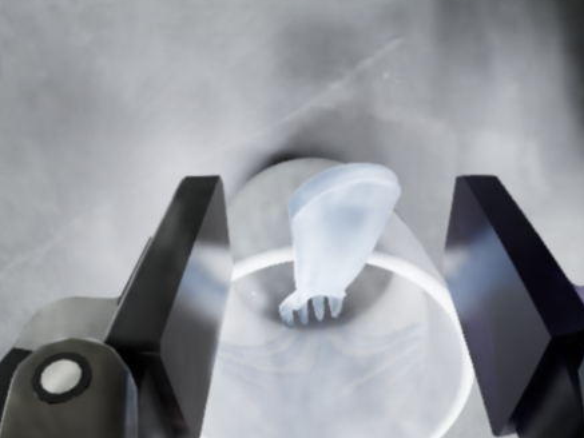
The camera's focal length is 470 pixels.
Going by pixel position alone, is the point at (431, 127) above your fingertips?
yes

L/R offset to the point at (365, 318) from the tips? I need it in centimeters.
right 2.1 centimeters

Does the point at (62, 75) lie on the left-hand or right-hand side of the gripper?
left

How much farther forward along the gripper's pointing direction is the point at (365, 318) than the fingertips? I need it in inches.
3.4 inches

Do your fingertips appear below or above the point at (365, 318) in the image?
above

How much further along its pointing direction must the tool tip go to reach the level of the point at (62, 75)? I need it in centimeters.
13.0 centimeters

